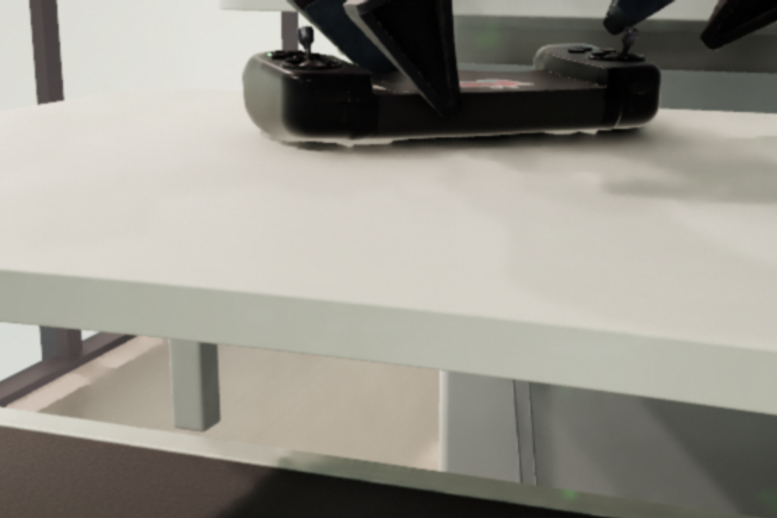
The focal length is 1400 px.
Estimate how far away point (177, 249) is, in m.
0.477
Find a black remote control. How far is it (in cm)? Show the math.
Position in the image: (576, 98)
Edges: (242, 85), (660, 87)
Size in the image = √((660 - 242)² + (87 - 85)²) = 418 px
Real size ≈ 22.2 cm
Distance from the camera = focal length × real size / size in the image = 1400 × 22.2 / 418 = 74.4 cm
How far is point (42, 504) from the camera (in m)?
0.802
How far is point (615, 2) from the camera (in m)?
0.746
